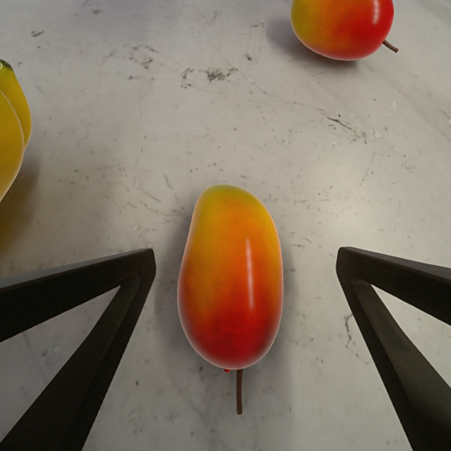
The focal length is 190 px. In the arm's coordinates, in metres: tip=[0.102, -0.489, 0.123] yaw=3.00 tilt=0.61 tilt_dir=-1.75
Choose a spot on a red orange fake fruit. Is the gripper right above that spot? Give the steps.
Red orange fake fruit: pixel (358, 13)
Going straight down, the gripper lands at: (245, 261)
Error right in the image ≈ 0.076 m
Error up in the image ≈ 0.165 m
Image right, in the arm's axes = (cos(yaw), sin(yaw)) = (cos(3.00), sin(3.00)) = (-0.990, 0.141)
Image up, in the arm's axes = (-sin(yaw), cos(yaw)) = (-0.141, -0.990)
Move = error right * image right + error up * image up = 0.076 * (-0.990, 0.141) + 0.165 * (-0.141, -0.990) = (-0.099, -0.153) m
New position = tip + move = (0.102, -0.489) + (-0.099, -0.153) = (0.003, -0.642) m
Distance to move = sqrt((-0.099)^2 + (-0.153)^2) = 0.182 m
Lined up (within 0.02 m)? 0.182 >= 0.02, so no
